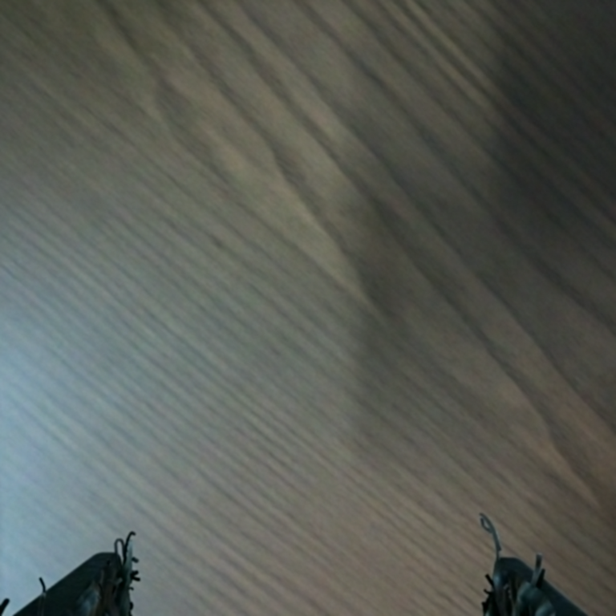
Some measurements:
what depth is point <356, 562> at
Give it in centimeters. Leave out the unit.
22.3
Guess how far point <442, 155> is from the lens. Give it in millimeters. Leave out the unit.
231
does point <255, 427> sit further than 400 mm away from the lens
no
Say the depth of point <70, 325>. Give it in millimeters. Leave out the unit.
210
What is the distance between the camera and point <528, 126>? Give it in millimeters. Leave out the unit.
236
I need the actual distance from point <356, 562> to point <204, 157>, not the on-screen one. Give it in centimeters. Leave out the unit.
14.7
